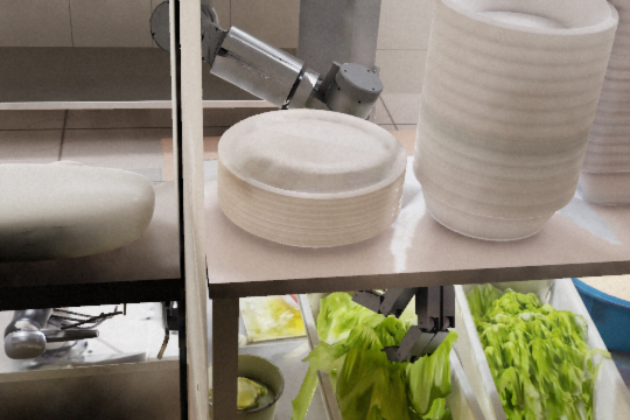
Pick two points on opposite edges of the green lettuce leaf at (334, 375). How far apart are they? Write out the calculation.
Real size ≈ 7.8 cm
Edge pixels: (319, 344), (345, 398)
Size in pixels = √((345 - 319)² + (398 - 344)²) = 60 px
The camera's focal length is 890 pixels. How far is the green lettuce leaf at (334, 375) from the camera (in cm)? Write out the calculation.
Depth = focal length · real size / size in pixels = 890 · 7.8 / 60 = 115.7 cm
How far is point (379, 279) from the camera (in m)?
0.877
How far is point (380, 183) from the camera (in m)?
0.867
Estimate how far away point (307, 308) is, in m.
1.200
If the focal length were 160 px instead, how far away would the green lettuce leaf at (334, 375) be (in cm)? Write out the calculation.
Depth = focal length · real size / size in pixels = 160 · 7.8 / 60 = 20.8 cm
